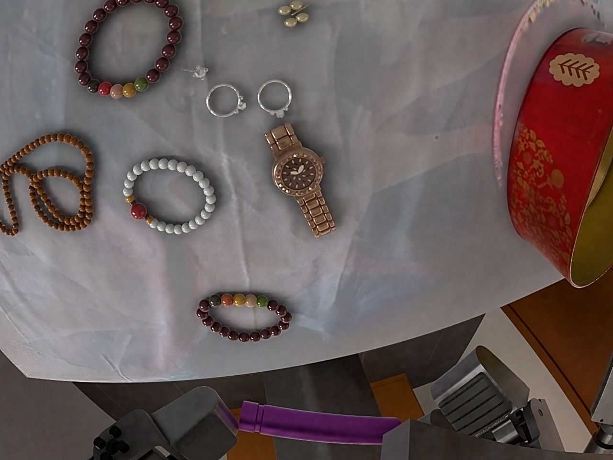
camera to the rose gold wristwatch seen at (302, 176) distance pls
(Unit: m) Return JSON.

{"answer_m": 0.182}

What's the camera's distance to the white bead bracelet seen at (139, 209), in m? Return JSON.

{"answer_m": 0.171}

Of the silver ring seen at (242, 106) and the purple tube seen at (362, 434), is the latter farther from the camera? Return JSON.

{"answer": false}

